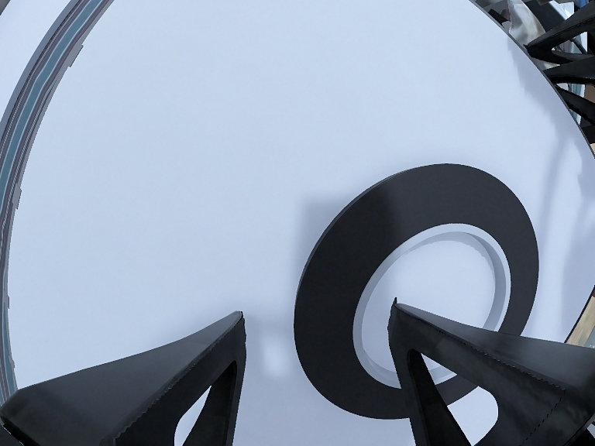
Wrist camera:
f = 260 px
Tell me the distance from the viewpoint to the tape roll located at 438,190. 8.4 centimetres.
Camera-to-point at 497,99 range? 8.6 centimetres.
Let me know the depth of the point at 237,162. 9.2 centimetres.
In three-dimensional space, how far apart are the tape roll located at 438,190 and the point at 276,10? 9.7 centimetres.
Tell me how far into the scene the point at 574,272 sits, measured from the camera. 9.7 centimetres.
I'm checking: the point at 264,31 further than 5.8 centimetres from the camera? Yes.
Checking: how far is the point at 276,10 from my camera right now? 8.3 centimetres.
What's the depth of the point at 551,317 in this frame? 10.0 centimetres.
